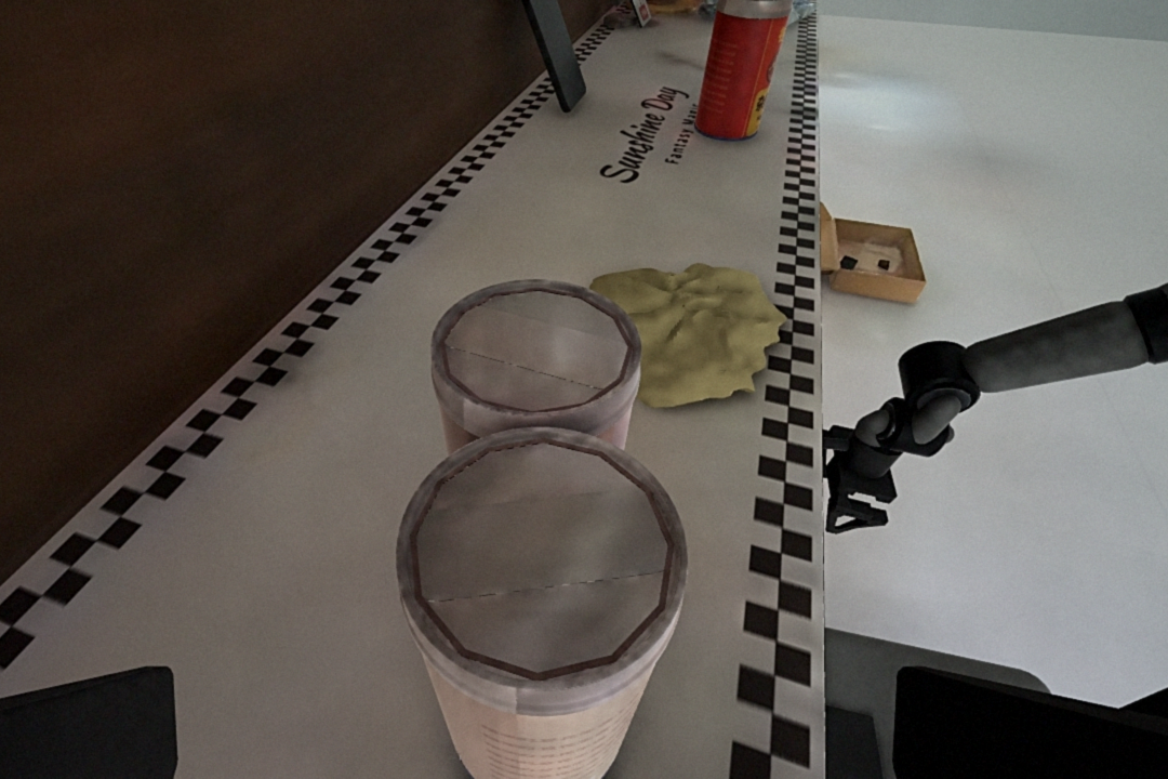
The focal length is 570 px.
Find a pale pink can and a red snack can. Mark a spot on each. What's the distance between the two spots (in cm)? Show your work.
Pale pink can: pixel (627, 354), depth ≈ 17.3 cm
Red snack can: pixel (744, 75), depth ≈ 53.4 cm
Offset across the image ≈ 33.0 cm
Depth offset = 53.4 - 17.3 = 36.1 cm
Straight-line distance = sqrt(offset across the image^2 + depth offset^2) = sqrt(33.0^2 + 36.1^2) = 48.9 cm
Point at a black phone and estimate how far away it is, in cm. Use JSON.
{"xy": [563, 52], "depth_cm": 62.3}
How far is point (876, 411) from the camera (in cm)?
63.1
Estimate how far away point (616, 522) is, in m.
0.132
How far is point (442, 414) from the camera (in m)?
0.179
